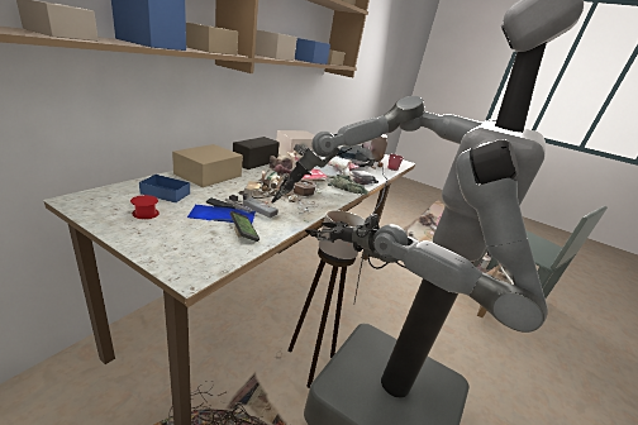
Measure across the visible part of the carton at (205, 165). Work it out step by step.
True span ≈ 32.3 cm
Endpoints: (173, 171), (242, 159)
Span in the image = √((242 - 173)² + (171 - 159)²) = 70 px
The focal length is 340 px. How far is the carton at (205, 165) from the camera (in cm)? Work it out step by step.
Depth = focal length · true span / span in the image = 340 · 32.3 / 70 = 156.9 cm
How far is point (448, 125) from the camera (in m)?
1.189
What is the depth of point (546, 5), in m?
0.782
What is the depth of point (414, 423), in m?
1.352
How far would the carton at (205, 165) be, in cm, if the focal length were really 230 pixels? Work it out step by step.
Depth = focal length · true span / span in the image = 230 · 32.3 / 70 = 106.1 cm
